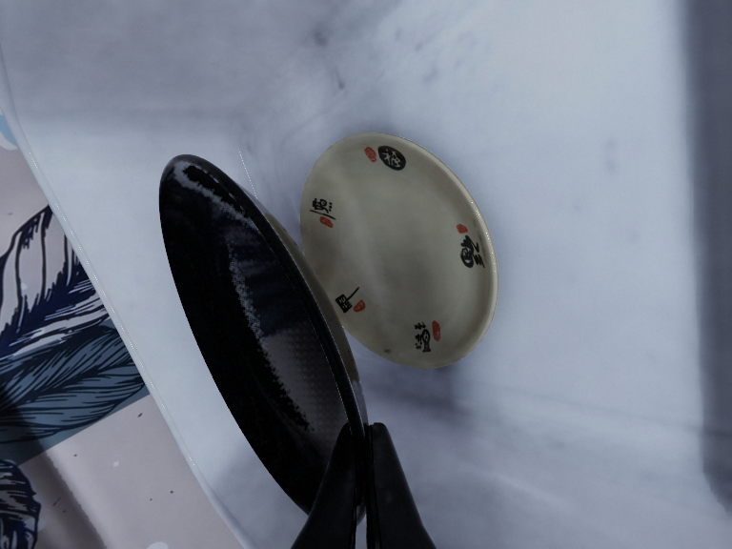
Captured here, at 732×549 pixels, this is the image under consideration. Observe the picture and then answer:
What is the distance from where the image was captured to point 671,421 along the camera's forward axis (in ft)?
0.477

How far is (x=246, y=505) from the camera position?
8.96 inches

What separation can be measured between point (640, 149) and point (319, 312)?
131 millimetres

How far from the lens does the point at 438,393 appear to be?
242mm

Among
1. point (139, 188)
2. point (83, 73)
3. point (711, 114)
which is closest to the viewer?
point (711, 114)

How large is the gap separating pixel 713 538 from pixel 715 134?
15.6cm

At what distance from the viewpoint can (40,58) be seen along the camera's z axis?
0.150m

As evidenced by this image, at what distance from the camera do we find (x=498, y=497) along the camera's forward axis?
174 millimetres

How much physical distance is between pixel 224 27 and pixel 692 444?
0.290m

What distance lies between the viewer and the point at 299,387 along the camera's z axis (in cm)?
13.9

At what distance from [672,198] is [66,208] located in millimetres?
325

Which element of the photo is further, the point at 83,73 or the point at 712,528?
the point at 83,73

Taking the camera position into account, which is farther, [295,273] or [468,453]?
[468,453]

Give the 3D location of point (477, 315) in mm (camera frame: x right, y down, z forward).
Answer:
(60, 23, 177)

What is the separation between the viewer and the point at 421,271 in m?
0.203

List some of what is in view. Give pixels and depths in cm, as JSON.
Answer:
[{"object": "black plate", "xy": [289, 402], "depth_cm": 15.5}, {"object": "cream plate", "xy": [391, 202], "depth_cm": 19.9}]

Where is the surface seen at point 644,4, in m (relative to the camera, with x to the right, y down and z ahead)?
(0.090, -0.087, 0.105)

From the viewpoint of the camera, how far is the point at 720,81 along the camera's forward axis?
0.330 feet
